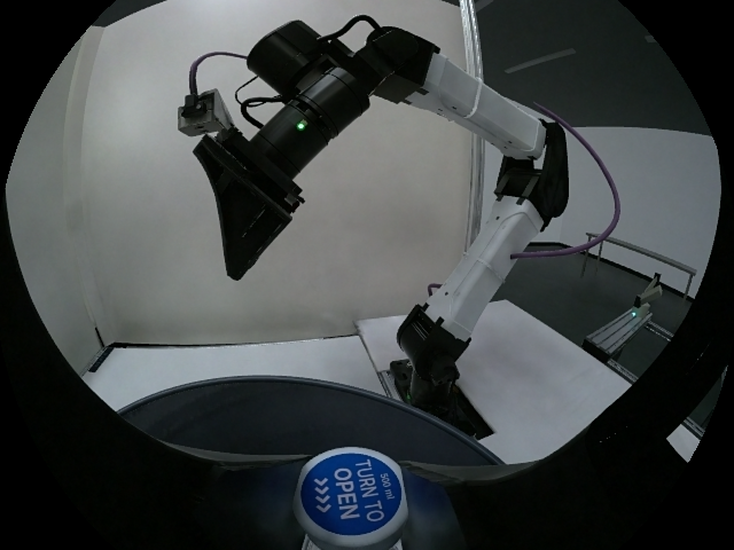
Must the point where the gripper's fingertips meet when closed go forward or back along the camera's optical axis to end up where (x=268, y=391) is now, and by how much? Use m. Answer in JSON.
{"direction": "forward", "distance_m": 0.043}

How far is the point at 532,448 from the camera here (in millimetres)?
262

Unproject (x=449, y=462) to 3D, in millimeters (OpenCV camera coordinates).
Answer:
(35, 81, 87)

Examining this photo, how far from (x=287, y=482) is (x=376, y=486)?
0.022m

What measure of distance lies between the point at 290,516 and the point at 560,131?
1.313 feet

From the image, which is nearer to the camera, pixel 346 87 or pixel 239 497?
pixel 239 497

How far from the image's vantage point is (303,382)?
0.367ft

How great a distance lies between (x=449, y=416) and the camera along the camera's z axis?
32.5cm

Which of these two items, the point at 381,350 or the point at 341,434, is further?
the point at 381,350

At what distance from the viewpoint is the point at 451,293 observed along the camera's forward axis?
302 mm

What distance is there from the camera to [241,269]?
208 mm

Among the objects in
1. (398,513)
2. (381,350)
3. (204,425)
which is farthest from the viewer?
(381,350)

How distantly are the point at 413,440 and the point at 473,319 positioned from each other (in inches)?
9.07

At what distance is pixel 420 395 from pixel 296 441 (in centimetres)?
25.8

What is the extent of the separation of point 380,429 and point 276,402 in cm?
5.4

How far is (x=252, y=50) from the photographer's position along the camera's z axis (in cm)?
14.8

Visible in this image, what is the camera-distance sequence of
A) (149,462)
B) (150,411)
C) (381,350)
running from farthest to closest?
(381,350), (150,411), (149,462)

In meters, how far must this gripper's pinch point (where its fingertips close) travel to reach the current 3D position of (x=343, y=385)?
0.041

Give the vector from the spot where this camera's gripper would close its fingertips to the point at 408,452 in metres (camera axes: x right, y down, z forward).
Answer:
(0.024, 0.026, 0.032)

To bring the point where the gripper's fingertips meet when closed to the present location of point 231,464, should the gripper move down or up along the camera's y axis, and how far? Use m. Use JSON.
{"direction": "up", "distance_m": 0.031}

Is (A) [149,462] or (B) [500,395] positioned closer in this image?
(A) [149,462]

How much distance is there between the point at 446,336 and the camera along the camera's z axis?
290 mm

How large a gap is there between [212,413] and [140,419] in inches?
1.64

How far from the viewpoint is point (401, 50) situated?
160 mm

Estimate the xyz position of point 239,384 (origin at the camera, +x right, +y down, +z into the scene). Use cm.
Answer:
(-6.4, 5.5, 10.9)

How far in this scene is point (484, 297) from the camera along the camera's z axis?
29.8 cm

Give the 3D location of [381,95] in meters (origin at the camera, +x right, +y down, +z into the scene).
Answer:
(0.016, -0.197, 0.234)
